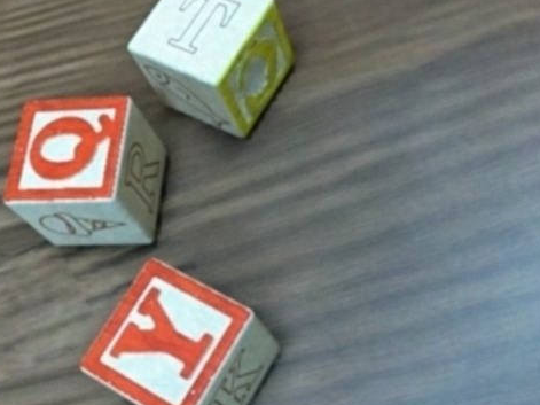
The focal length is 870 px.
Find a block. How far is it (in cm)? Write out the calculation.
Location: (209, 43)
Endpoints: (153, 9), (276, 88)
Apparent size = √((276 - 153)² + (88 - 9)²) = 146 px
Actual size ≈ 4.1 cm
Distance = focal length · actual size / apparent size = 870 · 4.1 / 146 = 24.4 cm
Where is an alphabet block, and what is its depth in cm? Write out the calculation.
Location: (106, 156)
Endpoints: (9, 172), (163, 169)
Apparent size = √((163 - 9)² + (172 - 169)²) = 154 px
Actual size ≈ 4.2 cm
Distance = focal length · actual size / apparent size = 870 · 4.2 / 154 = 23.7 cm
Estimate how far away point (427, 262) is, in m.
0.223
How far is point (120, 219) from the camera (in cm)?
22.2
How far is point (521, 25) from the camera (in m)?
0.248
